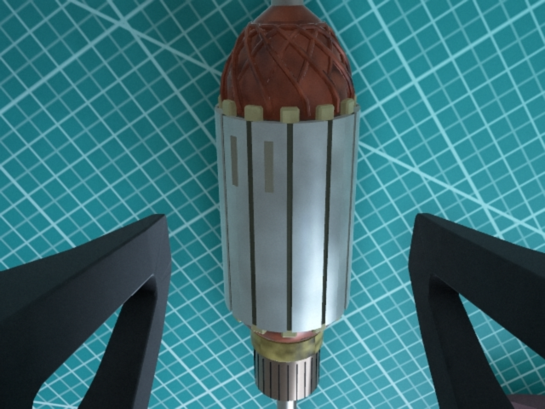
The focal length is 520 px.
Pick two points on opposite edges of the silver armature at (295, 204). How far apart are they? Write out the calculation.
True span ≈ 3.0 cm
Edges: (219, 204), (355, 204)
Span in the image = 355 - 219 = 136 px
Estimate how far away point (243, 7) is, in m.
0.119
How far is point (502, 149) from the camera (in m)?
0.133
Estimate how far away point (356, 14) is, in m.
0.120
